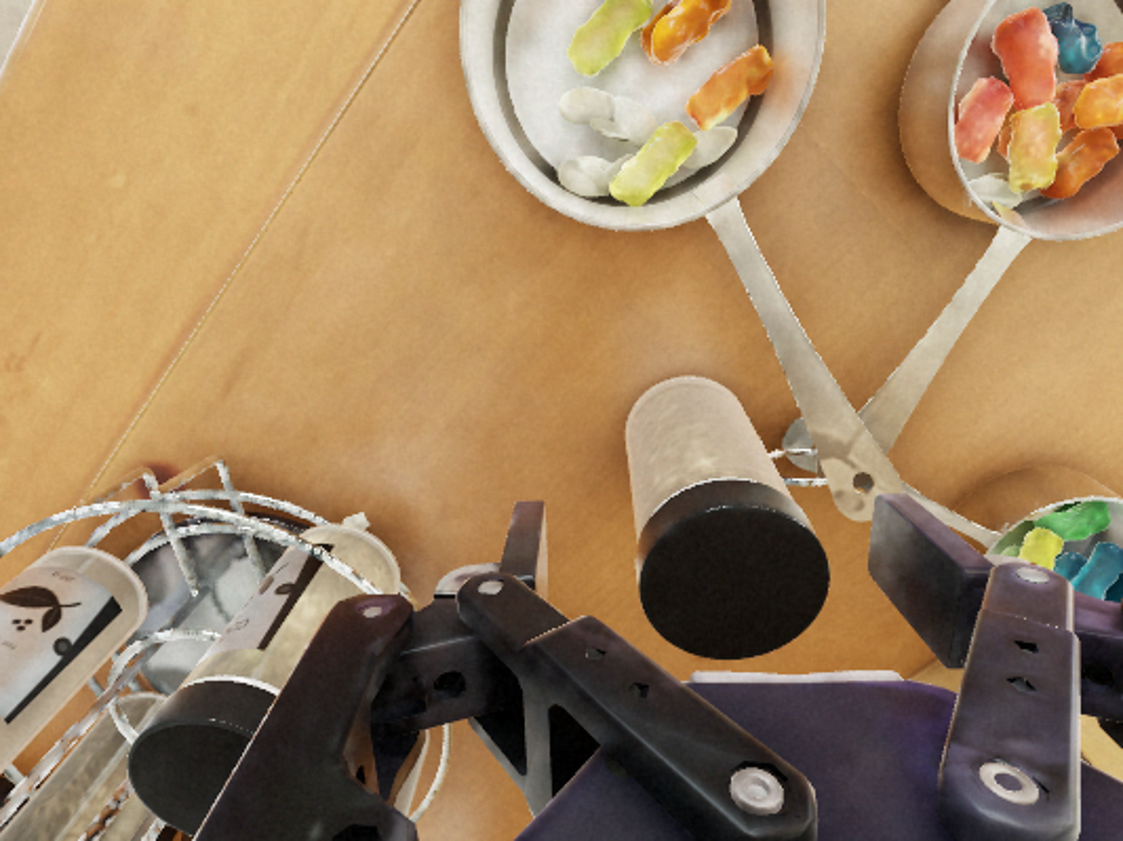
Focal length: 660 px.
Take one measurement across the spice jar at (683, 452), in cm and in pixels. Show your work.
Physical size ≈ 3.9 cm
Edges: (628, 467), (756, 433)
Apparent size = √((756 - 628)² + (467 - 433)²) = 132 px
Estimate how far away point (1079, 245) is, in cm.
20.8
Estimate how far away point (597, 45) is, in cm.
18.2
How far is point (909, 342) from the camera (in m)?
0.222
